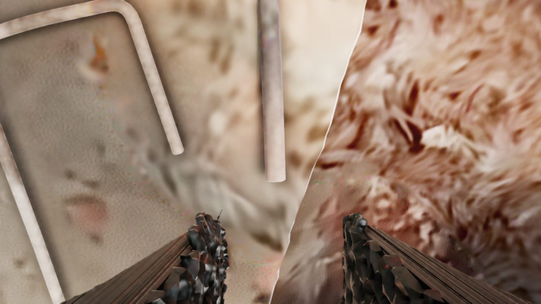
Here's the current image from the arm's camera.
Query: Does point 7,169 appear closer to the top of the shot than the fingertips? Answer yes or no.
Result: Yes.
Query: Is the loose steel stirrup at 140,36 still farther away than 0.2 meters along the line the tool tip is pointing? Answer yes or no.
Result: no
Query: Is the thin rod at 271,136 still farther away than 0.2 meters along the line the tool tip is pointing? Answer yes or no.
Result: no
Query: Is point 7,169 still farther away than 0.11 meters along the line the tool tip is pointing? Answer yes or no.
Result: no
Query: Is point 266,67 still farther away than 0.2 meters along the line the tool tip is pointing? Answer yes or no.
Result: no
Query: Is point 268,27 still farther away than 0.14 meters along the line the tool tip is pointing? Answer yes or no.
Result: no
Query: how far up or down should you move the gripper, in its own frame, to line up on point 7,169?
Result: Move the gripper 0.021 meters down.
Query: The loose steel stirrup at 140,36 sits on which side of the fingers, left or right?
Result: Left, I think.
